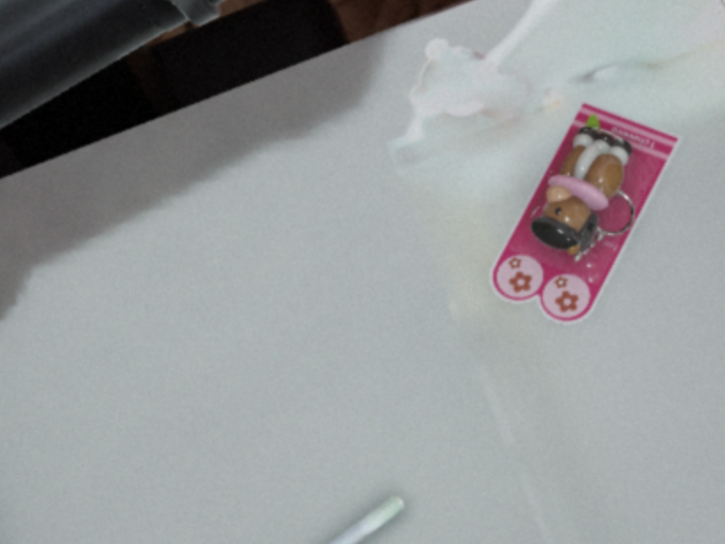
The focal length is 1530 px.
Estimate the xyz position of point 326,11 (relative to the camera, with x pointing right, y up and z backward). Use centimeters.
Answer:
(-4.4, 31.6, -186.0)

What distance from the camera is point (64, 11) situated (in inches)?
21.24

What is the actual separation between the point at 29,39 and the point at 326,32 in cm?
131.9

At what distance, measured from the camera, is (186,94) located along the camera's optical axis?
1.838 m

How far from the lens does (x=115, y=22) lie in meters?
0.548

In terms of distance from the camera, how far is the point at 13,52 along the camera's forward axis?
0.544 metres

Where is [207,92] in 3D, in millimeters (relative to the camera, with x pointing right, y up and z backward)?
(-186, 215, -1833)

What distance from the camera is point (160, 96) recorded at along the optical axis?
1.611 metres

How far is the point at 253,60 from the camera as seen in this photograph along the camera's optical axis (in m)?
1.840

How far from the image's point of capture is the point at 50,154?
1.517 m

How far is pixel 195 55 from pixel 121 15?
4.353 ft

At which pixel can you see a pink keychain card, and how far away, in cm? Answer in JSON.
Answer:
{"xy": [568, 241], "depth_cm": 82.9}

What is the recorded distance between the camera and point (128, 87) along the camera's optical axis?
1465mm

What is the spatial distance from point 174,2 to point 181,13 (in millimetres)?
24
